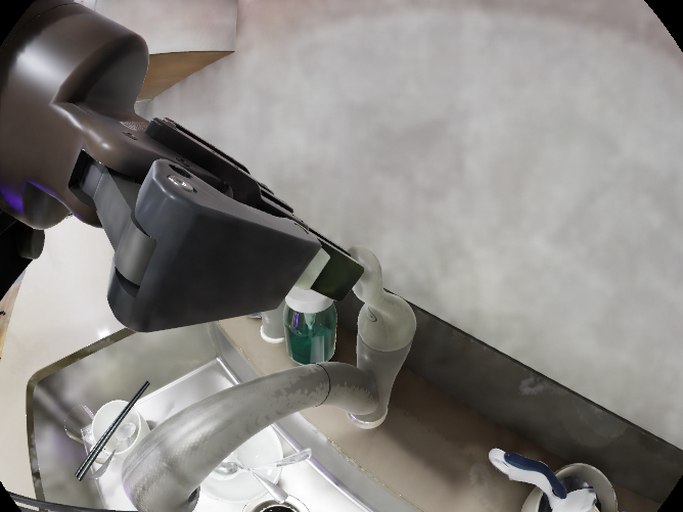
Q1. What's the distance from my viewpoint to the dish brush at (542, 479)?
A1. 153 millimetres

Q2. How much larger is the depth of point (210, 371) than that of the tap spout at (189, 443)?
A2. 426 millimetres

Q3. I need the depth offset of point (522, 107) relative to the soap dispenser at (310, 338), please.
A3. -150 millimetres

